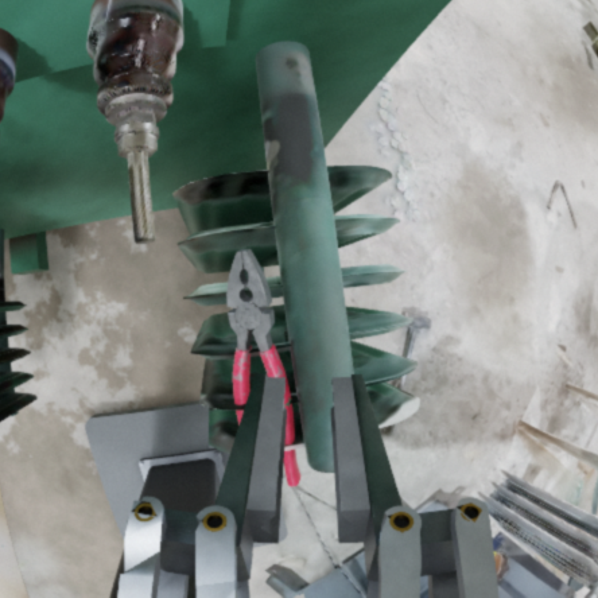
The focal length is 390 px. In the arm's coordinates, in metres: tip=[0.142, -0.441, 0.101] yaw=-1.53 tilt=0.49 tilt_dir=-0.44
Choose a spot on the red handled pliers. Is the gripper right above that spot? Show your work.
Red handled pliers: pixel (252, 318)
Where the gripper would land: (265, 350)
Offset right in the image ≈ -0.010 m
Offset up in the image ≈ 0.023 m
Image right, in the arm's axes = (cos(yaw), sin(yaw)) = (cos(-1.53), sin(-1.53)) = (0.041, -0.999)
Image up, in the arm's axes = (-sin(yaw), cos(yaw)) = (0.999, 0.041)
Move = offset right × image right + offset up × image up = -0.010 × (0.041, -0.999) + 0.023 × (0.999, 0.041) = (0.023, 0.011) m
New position = tip + move = (0.142, -0.441) + (0.023, 0.011) = (0.165, -0.430) m
Distance to move = √(0.023² + 0.011²) = 0.025 m
Lined up (within 0.02 m)? 0.025 ≥ 0.02, so no
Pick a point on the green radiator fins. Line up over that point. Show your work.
Green radiator fins: pixel (266, 200)
Where the gripper would land: (265, 350)
Offset right in the image ≈ 0.008 m
Offset up in the image ≈ 0.127 m
Image right, in the arm's axes = (cos(yaw), sin(yaw)) = (cos(-1.53), sin(-1.53)) = (0.041, -0.999)
Image up, in the arm's axes = (-sin(yaw), cos(yaw)) = (0.999, 0.041)
Move = offset right × image right + offset up × image up = 0.008 × (0.041, -0.999) + 0.127 × (0.999, 0.041) = (0.127, -0.003) m
New position = tip + move = (0.142, -0.441) + (0.127, -0.003) = (0.269, -0.444) m
Distance to move = √(0.127² + (-0.003)²) = 0.127 m
Lined up before moving (within 0.02 m)? 0.127 ≥ 0.02, so no
